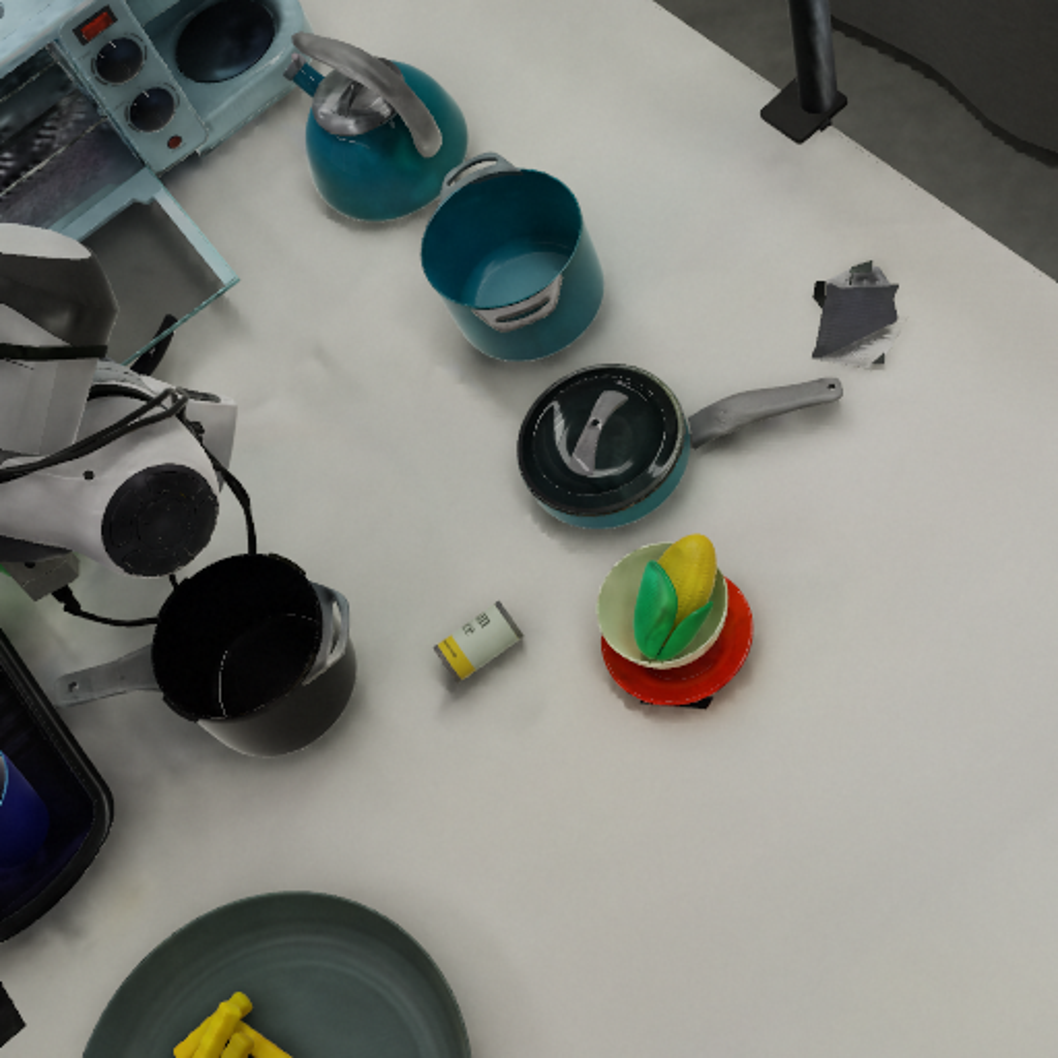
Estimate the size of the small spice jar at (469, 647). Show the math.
True size ≈ 5.2 cm
Endpoints: (444, 666), (512, 617)
Size in pixels = √((512 - 444)² + (666 - 617)²) = 84 px
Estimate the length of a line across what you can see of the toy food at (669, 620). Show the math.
True size ≈ 4.2 cm
Endpoints: (636, 599), (694, 637)
Size in pixels = √((694 - 636)² + (637 - 599)²) = 69 px
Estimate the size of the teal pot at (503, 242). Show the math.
True size ≈ 14.7 cm
Endpoints: (455, 167), (570, 344)
Size in pixels = √((570 - 455)² + (344 - 167)²) = 211 px
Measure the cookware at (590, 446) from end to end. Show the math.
True size ≈ 11.0 cm
Endpoints: (540, 497), (658, 379)
Size in pixels = √((658 - 540)² + (497 - 379)²) = 167 px
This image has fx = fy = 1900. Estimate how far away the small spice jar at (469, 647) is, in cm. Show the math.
Distance from the camera = focal length · true size / size in pixels = 1900 · 5.2 / 84 = 117.6 cm
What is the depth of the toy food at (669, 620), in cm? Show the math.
Distance from the camera = focal length · true size / size in pixels = 1900 · 4.2 / 69 = 115.7 cm
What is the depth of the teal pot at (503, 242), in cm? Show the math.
Distance from the camera = focal length · true size / size in pixels = 1900 · 14.7 / 211 = 132.4 cm
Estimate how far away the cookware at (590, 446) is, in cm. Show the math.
Distance from the camera = focal length · true size / size in pixels = 1900 · 11.0 / 167 = 125.1 cm
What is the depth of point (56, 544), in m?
1.057
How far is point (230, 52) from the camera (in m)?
1.482
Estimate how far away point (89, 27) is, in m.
1.329
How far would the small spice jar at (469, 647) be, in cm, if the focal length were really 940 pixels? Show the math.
Distance from the camera = focal length · true size / size in pixels = 940 · 5.2 / 84 = 58.2 cm
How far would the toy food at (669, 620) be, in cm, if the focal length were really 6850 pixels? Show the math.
Distance from the camera = focal length · true size / size in pixels = 6850 · 4.2 / 69 = 417.0 cm
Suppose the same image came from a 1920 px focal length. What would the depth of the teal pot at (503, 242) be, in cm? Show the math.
Distance from the camera = focal length · true size / size in pixels = 1920 · 14.7 / 211 = 133.8 cm
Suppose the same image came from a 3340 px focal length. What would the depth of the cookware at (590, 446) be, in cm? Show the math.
Distance from the camera = focal length · true size / size in pixels = 3340 · 11.0 / 167 = 220.0 cm
